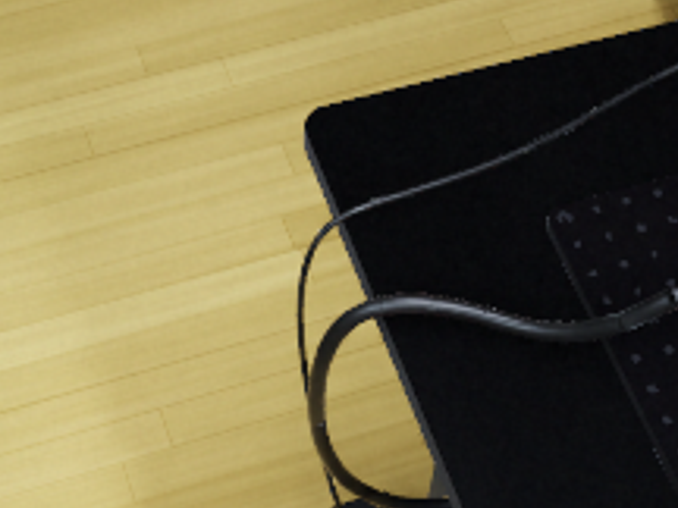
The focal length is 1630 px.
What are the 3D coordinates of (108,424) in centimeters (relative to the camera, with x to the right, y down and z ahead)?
(-28.4, 21.1, 199.7)

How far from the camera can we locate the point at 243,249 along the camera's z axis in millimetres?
2149

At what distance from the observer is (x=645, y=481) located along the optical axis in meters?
1.115

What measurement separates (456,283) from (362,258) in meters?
0.072

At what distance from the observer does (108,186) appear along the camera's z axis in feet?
7.206

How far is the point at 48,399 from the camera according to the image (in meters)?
2.013

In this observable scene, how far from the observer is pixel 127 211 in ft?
7.135

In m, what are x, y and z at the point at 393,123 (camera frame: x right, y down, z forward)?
(0.042, -0.101, 1.276)

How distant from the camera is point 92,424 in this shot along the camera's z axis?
6.549 ft

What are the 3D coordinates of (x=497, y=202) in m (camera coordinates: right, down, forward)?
(0.119, -0.039, 1.239)

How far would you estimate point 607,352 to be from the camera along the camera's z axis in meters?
1.169

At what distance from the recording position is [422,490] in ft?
6.450

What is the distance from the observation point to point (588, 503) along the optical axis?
1103 millimetres
